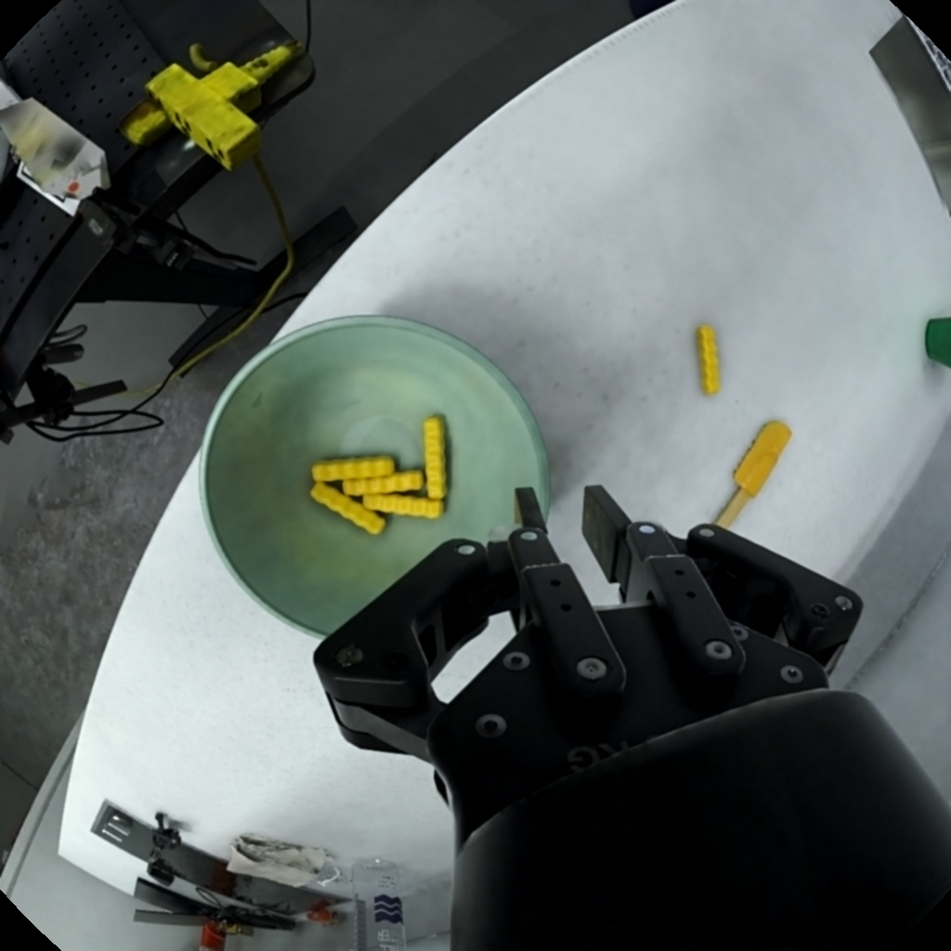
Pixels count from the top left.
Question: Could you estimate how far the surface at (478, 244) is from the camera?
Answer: around 237 mm

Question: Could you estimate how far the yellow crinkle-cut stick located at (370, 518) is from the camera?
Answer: around 261 mm

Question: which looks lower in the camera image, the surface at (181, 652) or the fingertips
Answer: the surface at (181, 652)

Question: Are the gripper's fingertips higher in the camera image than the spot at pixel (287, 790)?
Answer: yes

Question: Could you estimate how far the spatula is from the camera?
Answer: around 307 mm

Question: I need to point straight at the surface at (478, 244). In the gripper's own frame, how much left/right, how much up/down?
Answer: left: 30 mm, up: 118 mm

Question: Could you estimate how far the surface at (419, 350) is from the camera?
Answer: around 197 mm

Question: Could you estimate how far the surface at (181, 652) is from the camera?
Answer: around 300 mm

